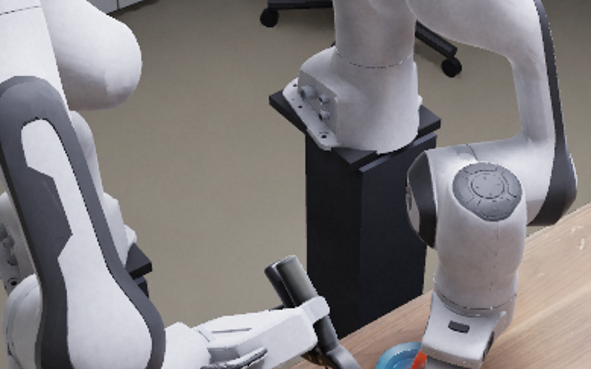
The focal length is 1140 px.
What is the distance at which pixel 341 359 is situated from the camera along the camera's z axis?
40.41 inches

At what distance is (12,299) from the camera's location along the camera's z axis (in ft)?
3.052

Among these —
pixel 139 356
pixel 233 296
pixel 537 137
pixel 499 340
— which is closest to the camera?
pixel 139 356

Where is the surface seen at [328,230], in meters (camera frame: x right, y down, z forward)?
(0.053, 0.072, 1.799)

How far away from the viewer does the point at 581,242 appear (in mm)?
1518

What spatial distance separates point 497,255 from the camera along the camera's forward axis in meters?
1.128

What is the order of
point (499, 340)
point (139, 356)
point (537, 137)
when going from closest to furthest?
point (139, 356), point (537, 137), point (499, 340)

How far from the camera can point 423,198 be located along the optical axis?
1.190 meters

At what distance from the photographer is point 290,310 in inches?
37.50

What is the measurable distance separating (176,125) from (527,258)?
5.817ft

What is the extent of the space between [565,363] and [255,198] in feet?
5.267

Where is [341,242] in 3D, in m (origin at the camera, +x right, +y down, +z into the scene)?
(0.071, 0.091, 1.781)

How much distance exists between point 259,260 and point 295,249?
0.311 feet

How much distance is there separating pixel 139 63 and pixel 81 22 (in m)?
0.084

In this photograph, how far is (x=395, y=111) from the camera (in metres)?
1.623

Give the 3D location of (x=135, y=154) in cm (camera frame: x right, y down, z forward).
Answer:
(-42.8, -8.1, 304.1)

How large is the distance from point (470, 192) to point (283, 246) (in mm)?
1665

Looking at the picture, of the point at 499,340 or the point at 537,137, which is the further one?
the point at 499,340

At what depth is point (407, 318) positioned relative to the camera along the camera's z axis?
1.421 metres

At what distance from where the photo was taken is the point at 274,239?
2.786 metres

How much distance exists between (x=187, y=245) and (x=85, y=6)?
1.602 metres

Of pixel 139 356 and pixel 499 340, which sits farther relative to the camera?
pixel 499 340
